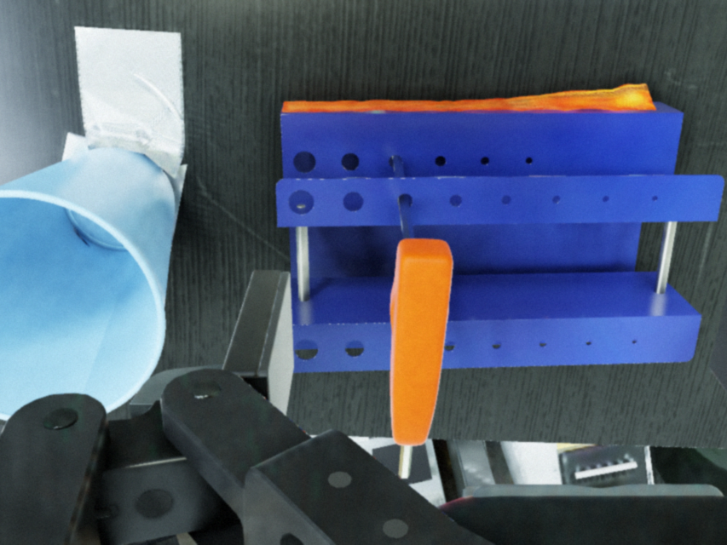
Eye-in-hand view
the spot at x=238, y=391 depth from viewpoint:
10.4 centimetres
the spot at x=13, y=391 depth (from camera):
29.2 centimetres
the spot at x=706, y=418 depth from viewpoint:
45.6 centimetres
the spot at x=439, y=354 → the spot at x=325, y=172 length:
14.8 centimetres
the spot at x=325, y=172 vs the spot at x=644, y=513 farther:
The spot at x=325, y=172
deeper object, the spot at x=386, y=245 vs the spot at x=439, y=354:
The spot at x=386, y=245
